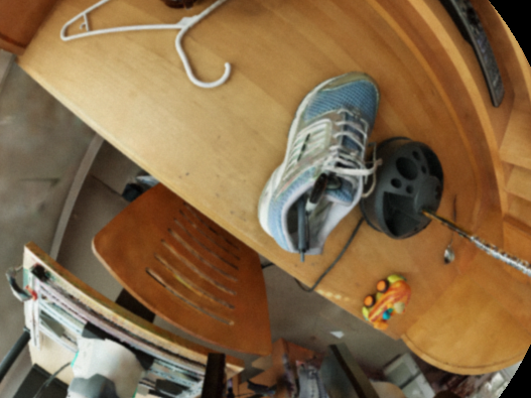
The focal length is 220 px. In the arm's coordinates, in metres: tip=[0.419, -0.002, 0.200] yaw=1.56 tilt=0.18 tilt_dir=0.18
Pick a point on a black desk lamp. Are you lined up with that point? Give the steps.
Black desk lamp: at (414, 170)
Where the gripper would land: (242, 195)
Offset right in the picture ≈ 0.239 m
Offset up in the picture ≈ 0.057 m
Picture right, in the arm's axes = (cos(yaw), sin(yaw)) = (cos(1.56), sin(1.56)) = (0.011, 1.000)
Picture up, in the arm's axes = (-sin(yaw), cos(yaw)) = (-1.000, 0.011)
Move = offset right × picture right + offset up × picture up = 0.239 × (0.011, 1.000) + 0.057 × (-1.000, 0.011) = (-0.054, 0.240) m
New position = tip + move = (0.419, -0.002) + (-0.054, 0.240) = (0.365, 0.238) m
Distance to move = √((-0.054)² + 0.240²) = 0.246 m
Lined up (within 0.02 m)? 0.246 ≥ 0.02, so no
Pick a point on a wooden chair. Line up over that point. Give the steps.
Wooden chair: at (190, 236)
Where the gripper would land: (242, 195)
Offset right in the picture ≈ -0.111 m
Offset up in the picture ≈ -0.140 m
Picture right, in the arm's axes = (cos(yaw), sin(yaw)) = (cos(1.56), sin(1.56)) = (0.011, 1.000)
Picture up, in the arm's axes = (-sin(yaw), cos(yaw)) = (-1.000, 0.011)
Move = offset right × picture right + offset up × picture up = -0.111 × (0.011, 1.000) + (-0.140) × (-1.000, 0.011) = (0.139, -0.113) m
New position = tip + move = (0.419, -0.002) + (0.139, -0.113) = (0.558, -0.115) m
Distance to move = √(0.139² + (-0.113)²) = 0.179 m
Lined up to begin with (within 0.02 m)? 0.179 ≥ 0.02, so no
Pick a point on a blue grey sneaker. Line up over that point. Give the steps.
Blue grey sneaker: at (339, 101)
Where the gripper would land: (242, 195)
Offset right in the picture ≈ 0.113 m
Offset up in the picture ≈ 0.133 m
Picture right, in the arm's axes = (cos(yaw), sin(yaw)) = (cos(1.56), sin(1.56)) = (0.011, 1.000)
Picture up, in the arm's axes = (-sin(yaw), cos(yaw)) = (-1.000, 0.011)
Move = offset right × picture right + offset up × picture up = 0.113 × (0.011, 1.000) + 0.133 × (-1.000, 0.011) = (-0.132, 0.114) m
New position = tip + move = (0.419, -0.002) + (-0.132, 0.114) = (0.287, 0.112) m
Distance to move = √((-0.132)² + 0.114²) = 0.174 m
Lined up to begin with (within 0.02 m)? 0.174 ≥ 0.02, so no
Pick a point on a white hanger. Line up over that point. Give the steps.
White hanger: at (191, 21)
Where the gripper would land: (242, 195)
Offset right in the picture ≈ -0.071 m
Offset up in the picture ≈ 0.256 m
Picture right, in the arm's axes = (cos(yaw), sin(yaw)) = (cos(1.56), sin(1.56)) = (0.011, 1.000)
Picture up, in the arm's axes = (-sin(yaw), cos(yaw)) = (-1.000, 0.011)
Move = offset right × picture right + offset up × picture up = -0.071 × (0.011, 1.000) + 0.256 × (-1.000, 0.011) = (-0.257, -0.068) m
New position = tip + move = (0.419, -0.002) + (-0.257, -0.068) = (0.162, -0.070) m
Distance to move = √((-0.257)² + (-0.068)²) = 0.266 m
Lined up to begin with (within 0.02 m)? 0.266 ≥ 0.02, so no
